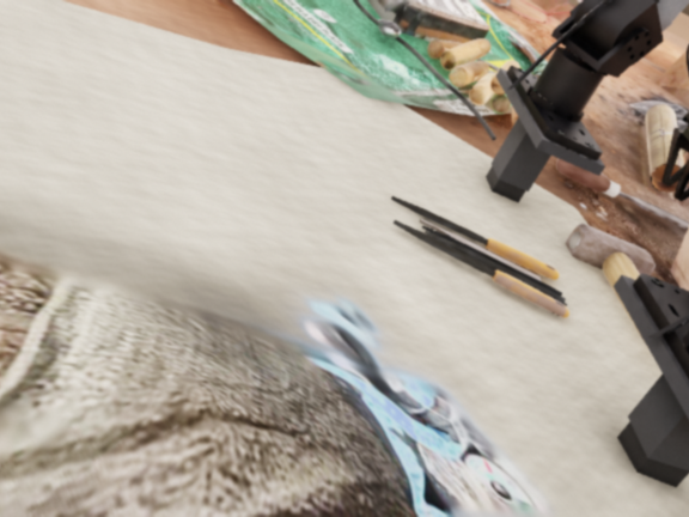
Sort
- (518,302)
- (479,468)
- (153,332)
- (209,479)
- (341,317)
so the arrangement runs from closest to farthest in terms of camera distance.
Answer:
(209,479) < (153,332) < (479,468) < (341,317) < (518,302)

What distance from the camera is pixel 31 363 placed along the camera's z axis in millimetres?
319

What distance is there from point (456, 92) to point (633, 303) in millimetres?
635

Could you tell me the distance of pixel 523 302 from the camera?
77.5 cm

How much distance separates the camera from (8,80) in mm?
582

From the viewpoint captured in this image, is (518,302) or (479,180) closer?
(518,302)

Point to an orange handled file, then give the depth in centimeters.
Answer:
[531, 261], 84.0 centimeters

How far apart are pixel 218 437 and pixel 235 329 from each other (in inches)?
3.61

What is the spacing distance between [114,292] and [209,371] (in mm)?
63

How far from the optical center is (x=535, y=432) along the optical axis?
21.80 inches

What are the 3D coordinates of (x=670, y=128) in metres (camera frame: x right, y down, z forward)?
(0.558, -0.222, 1.415)

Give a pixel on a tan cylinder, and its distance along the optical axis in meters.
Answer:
[468,49], 1.289 meters

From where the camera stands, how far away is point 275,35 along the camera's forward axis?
1093 millimetres

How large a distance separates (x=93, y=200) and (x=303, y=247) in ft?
0.531

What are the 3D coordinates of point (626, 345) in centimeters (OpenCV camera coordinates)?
(27.4, 8.4, 80.6)

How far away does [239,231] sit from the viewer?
545 millimetres

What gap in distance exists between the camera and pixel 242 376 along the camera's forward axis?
1.220 ft

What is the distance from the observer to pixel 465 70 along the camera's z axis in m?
1.243

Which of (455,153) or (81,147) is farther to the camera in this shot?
(455,153)
